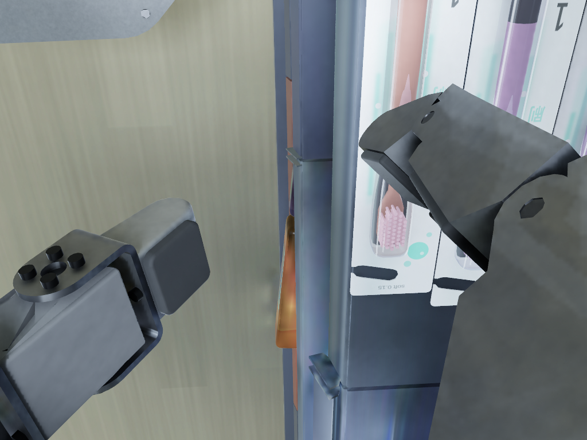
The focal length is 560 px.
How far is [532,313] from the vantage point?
6.6cm

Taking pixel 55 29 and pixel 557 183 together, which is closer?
pixel 557 183

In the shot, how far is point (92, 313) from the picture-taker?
13.6cm

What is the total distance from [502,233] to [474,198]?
13 millimetres

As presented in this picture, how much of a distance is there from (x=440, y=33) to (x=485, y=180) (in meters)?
0.198

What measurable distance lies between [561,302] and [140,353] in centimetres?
12.2

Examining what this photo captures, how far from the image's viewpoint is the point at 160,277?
0.500ft

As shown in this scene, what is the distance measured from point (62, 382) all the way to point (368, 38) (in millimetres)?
206

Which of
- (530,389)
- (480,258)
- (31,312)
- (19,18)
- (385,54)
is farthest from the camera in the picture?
(19,18)

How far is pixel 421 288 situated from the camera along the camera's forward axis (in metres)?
0.353

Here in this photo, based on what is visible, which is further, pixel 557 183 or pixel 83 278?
pixel 83 278

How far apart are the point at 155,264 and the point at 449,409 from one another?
10.1 cm

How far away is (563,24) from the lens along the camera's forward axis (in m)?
0.269

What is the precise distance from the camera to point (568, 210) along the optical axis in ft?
0.239

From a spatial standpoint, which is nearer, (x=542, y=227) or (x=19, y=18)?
(x=542, y=227)

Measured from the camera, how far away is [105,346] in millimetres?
143

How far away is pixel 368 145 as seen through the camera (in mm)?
152

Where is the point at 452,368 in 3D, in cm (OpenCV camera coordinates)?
(2.0, 1.9, 7.0)

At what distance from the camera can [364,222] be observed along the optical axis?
1.061ft

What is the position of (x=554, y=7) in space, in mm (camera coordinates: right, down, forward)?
(124, -101, 265)

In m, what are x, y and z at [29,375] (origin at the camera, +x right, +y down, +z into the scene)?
(-0.059, 0.035, 0.124)

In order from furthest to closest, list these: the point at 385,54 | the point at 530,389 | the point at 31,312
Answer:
the point at 385,54
the point at 31,312
the point at 530,389
